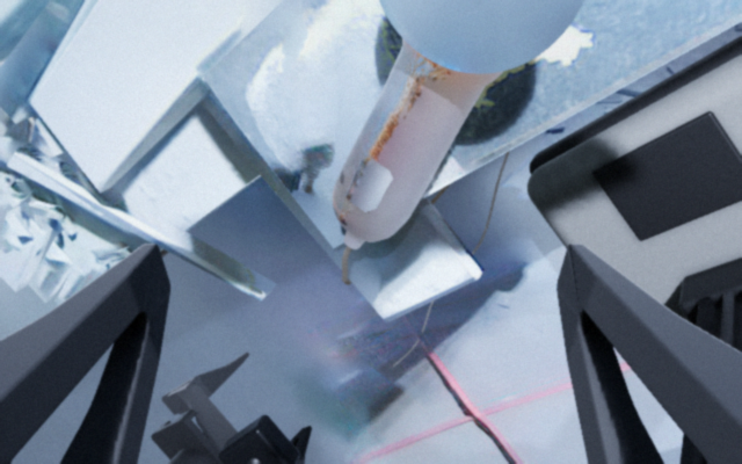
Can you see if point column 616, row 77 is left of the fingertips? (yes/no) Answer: No.
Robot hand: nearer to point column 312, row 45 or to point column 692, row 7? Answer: Point column 692, row 7.
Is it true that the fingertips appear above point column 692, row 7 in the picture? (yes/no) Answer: No.
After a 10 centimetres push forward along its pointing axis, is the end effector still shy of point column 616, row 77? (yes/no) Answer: Yes.
